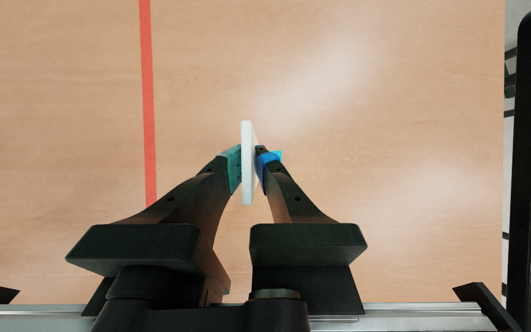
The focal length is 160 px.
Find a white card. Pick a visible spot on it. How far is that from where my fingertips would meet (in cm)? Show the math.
Where the fingertips would meet: pixel (249, 150), depth ~ 11.7 cm
White card: pixel (251, 183), depth ~ 9.3 cm
Ahead = object depth - fingertip depth = 9.3 - 11.7 = -2.4 cm
Right of the fingertips ~ 0.3 cm
Down from the fingertips ~ 2.1 cm
Straight-line distance = sqrt(ahead**2 + right**2 + down**2) = sqrt((-2.4)**2 + 0.3**2 + 2.1**2) = 3.2 cm
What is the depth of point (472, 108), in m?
0.264
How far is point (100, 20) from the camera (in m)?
0.283
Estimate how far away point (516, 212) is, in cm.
28.4
